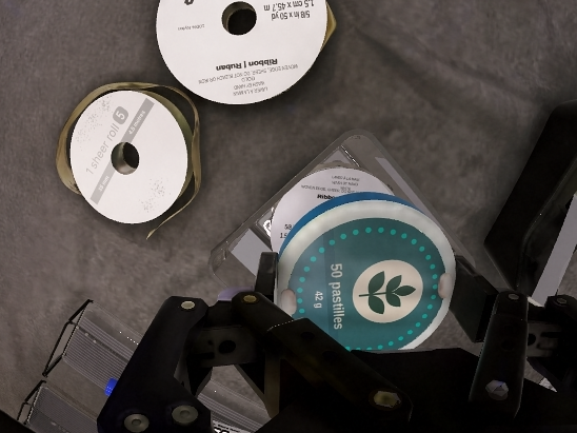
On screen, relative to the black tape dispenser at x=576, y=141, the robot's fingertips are lower.
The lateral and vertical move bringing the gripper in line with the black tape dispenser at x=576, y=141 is 14 centimeters to the right and 6 centimeters up.
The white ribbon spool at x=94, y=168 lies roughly 17 centimeters from the fingertips.
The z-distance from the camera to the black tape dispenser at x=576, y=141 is 20 centimeters.
